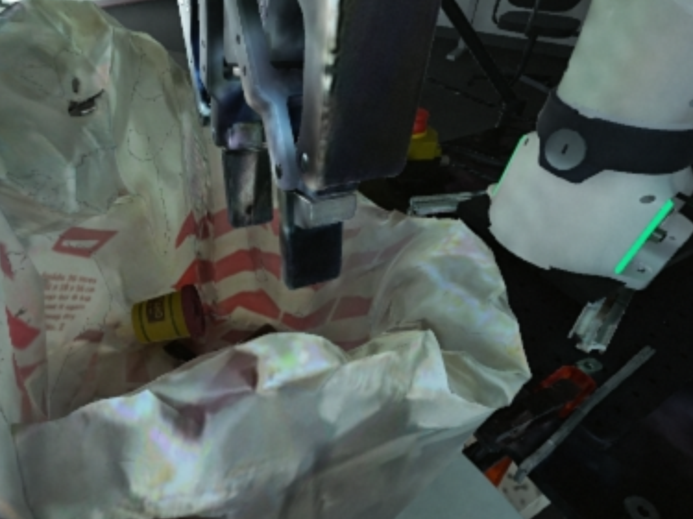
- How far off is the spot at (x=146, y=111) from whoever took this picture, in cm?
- 24.4 cm
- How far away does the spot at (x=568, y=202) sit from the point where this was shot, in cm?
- 39.0 cm
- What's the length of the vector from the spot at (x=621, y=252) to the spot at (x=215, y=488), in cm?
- 40.5 cm
